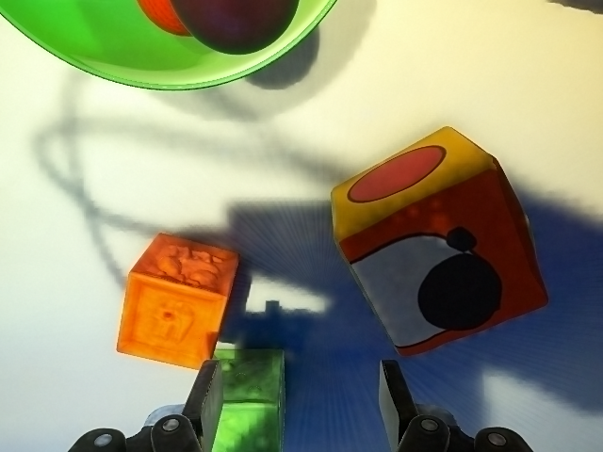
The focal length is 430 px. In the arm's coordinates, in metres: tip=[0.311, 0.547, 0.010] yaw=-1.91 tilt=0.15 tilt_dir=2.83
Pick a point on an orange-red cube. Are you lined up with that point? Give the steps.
Orange-red cube: pixel (197, 279)
Going straight down, the gripper lands at: (300, 258)
Offset right in the image ≈ -0.057 m
Offset up in the image ≈ 0.008 m (measured parallel to the ground, though from here the point appears below the landing spot)
Image right, in the arm's axes = (cos(yaw), sin(yaw)) = (cos(-1.91), sin(-1.91)) = (-0.333, -0.943)
Image up, in the arm's axes = (-sin(yaw), cos(yaw)) = (0.943, -0.333)
Move = offset right × image right + offset up × image up = -0.057 × (-0.333, -0.943) + 0.008 × (0.943, -0.333) = (0.027, 0.051) m
New position = tip + move = (0.311, 0.547) + (0.027, 0.051) = (0.338, 0.598) m
Length of the move = √(0.027² + 0.051²) = 0.058 m
Lined up (within 0.02 m)? 0.058 ≥ 0.02, so no
